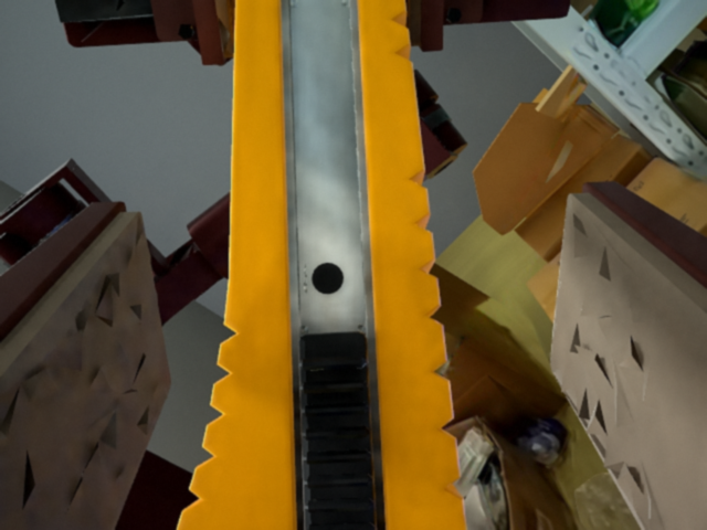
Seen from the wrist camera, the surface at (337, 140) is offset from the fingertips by 0.2 centimetres to the left.
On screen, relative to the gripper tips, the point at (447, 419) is lower.
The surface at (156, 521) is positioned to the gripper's left.
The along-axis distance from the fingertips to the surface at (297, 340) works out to 1.2 centimetres.
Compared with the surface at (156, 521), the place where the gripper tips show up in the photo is higher.
